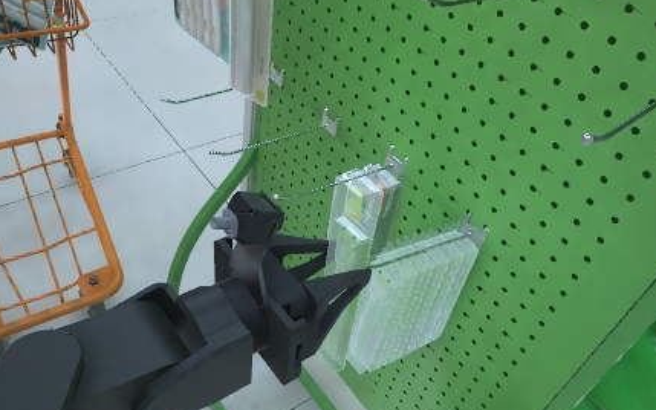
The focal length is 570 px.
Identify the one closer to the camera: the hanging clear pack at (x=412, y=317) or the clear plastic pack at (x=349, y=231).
The clear plastic pack
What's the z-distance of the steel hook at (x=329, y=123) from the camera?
Approximately 749mm
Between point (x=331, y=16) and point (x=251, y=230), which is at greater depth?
Point (x=331, y=16)
